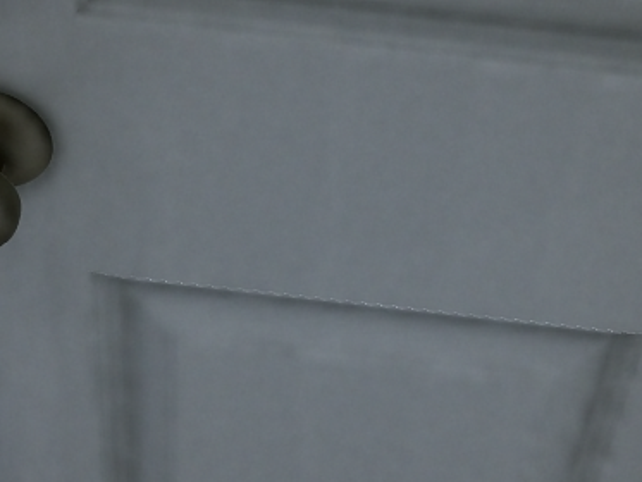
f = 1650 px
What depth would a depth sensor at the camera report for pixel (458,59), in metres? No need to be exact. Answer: 0.75
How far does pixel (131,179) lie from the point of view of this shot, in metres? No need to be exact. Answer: 0.82
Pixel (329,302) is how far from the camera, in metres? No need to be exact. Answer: 0.90
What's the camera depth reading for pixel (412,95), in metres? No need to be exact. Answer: 0.77
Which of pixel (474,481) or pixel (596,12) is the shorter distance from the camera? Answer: pixel (596,12)
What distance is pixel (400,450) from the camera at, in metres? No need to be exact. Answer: 0.97
